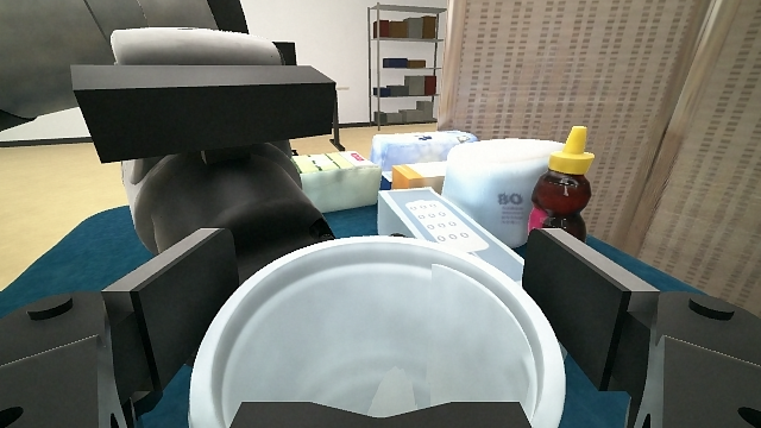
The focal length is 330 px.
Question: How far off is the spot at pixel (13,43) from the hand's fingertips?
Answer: I'd put it at 17.5 centimeters.

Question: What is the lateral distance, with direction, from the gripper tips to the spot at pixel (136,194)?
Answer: It's 11.3 centimeters to the left.

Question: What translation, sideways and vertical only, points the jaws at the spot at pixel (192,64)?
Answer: Move 7.7 centimeters to the left and 6.0 centimeters up to align with the spot at pixel (192,64).

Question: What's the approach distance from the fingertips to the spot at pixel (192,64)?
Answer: The spot at pixel (192,64) is 5.2 centimeters ahead.

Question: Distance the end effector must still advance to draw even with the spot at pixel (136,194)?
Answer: 5.3 centimeters or so.

